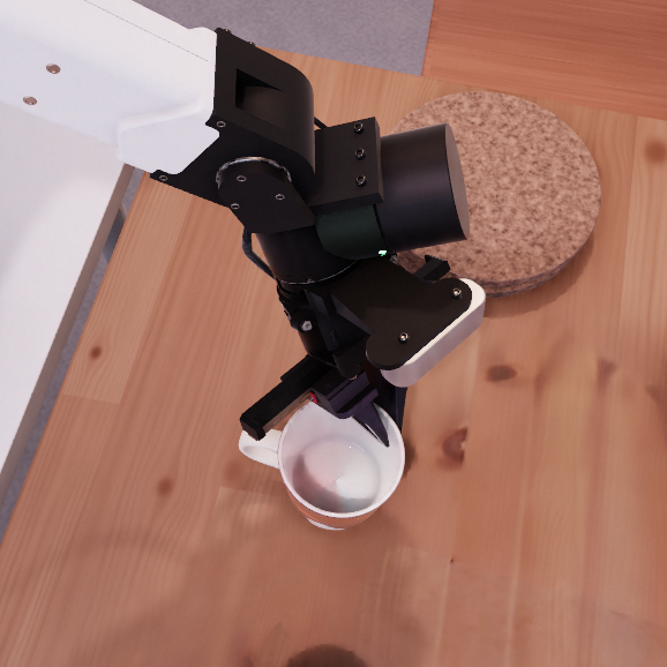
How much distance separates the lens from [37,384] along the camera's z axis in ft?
2.095

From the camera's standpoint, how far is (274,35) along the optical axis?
1770mm

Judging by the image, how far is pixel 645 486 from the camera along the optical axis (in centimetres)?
62.4

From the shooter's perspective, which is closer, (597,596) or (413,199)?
(413,199)

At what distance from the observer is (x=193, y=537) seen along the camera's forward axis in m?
0.606

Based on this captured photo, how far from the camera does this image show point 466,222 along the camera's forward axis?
0.450 metres

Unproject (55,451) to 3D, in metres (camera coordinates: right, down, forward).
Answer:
(-0.204, 0.087, 0.631)

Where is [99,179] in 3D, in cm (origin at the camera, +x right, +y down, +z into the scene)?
(-19.5, -12.8, 71.1)

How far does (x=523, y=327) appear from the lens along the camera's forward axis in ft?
2.219

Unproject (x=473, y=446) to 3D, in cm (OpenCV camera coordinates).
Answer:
(10.5, 8.4, 63.5)

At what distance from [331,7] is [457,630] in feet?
4.981

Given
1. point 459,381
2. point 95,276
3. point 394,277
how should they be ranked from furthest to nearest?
point 95,276 → point 459,381 → point 394,277

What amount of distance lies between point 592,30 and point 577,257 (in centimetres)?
64.4

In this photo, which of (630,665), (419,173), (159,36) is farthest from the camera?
(630,665)

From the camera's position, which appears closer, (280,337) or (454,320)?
(454,320)

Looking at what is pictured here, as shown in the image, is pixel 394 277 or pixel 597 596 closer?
pixel 394 277

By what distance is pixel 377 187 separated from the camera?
0.409 metres

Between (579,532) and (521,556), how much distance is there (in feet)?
0.154

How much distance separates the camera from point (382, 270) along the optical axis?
1.512 ft

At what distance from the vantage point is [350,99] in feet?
2.523

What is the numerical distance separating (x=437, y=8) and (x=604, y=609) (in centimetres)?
91.2

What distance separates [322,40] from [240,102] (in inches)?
58.07

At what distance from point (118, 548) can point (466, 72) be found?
83.5cm
